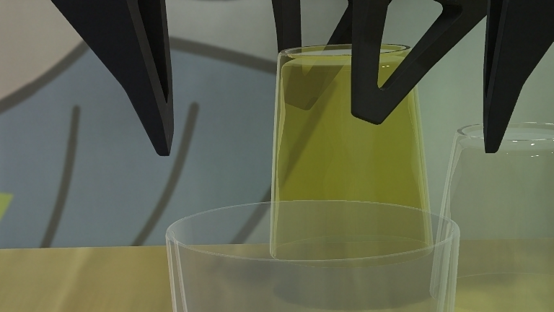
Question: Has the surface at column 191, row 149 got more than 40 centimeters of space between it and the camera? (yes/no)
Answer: yes

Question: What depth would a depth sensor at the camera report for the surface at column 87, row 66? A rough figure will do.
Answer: About 89 centimeters from the camera.

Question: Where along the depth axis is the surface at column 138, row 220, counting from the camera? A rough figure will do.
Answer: Estimated at 90 centimeters.

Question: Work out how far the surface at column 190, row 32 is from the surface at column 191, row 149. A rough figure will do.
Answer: Just about 6 centimeters.

